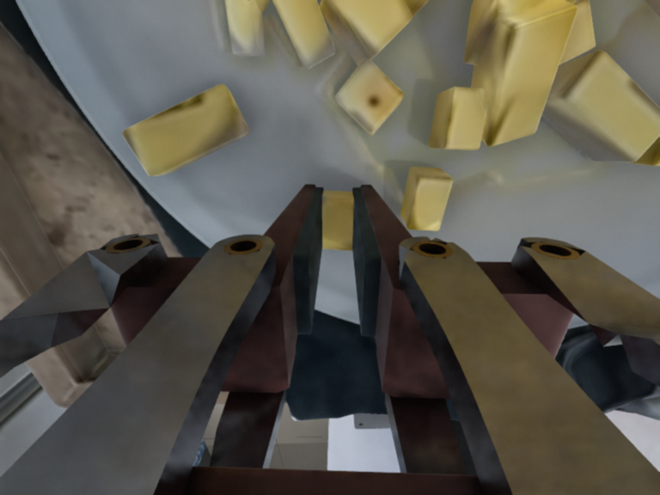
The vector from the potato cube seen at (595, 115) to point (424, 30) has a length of 6 cm.
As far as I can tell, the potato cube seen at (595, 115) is 8 cm from the camera.
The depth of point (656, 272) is 12 cm.
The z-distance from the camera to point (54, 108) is 11 cm.
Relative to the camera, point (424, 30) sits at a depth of 9 cm.
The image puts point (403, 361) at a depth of 5 cm.
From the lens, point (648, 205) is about 11 cm away.
